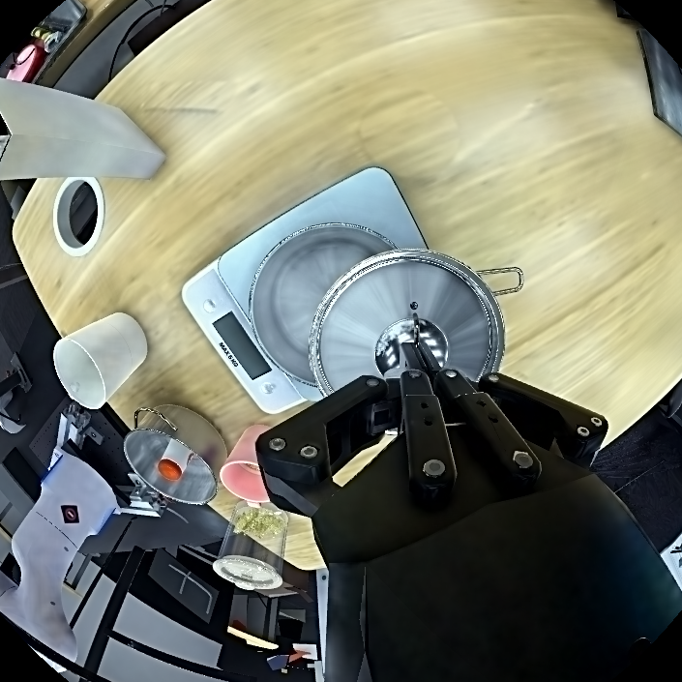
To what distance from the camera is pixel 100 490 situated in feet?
1.221

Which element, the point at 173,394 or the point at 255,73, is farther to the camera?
the point at 173,394

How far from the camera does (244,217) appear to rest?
226 mm

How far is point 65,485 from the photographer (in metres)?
0.321

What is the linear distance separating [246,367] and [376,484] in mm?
213

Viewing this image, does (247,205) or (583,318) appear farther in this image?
(583,318)

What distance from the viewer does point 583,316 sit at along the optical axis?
0.843 feet

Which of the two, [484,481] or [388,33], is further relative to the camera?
[388,33]

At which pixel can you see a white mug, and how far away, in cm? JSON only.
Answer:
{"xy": [82, 375], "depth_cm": 22.7}

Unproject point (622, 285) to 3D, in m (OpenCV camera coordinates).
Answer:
(0.333, -0.064, 0.240)

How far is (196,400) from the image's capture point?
0.300 metres

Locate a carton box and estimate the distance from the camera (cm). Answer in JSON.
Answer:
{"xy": [101, 130], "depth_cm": 12.6}

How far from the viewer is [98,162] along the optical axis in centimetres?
13.1

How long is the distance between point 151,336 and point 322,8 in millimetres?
360

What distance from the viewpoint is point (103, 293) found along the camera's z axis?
25.0 cm

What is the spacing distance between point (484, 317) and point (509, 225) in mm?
125

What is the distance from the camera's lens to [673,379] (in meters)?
0.297

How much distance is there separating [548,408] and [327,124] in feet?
0.787

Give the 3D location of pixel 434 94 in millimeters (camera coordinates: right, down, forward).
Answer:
(78, -204, 181)
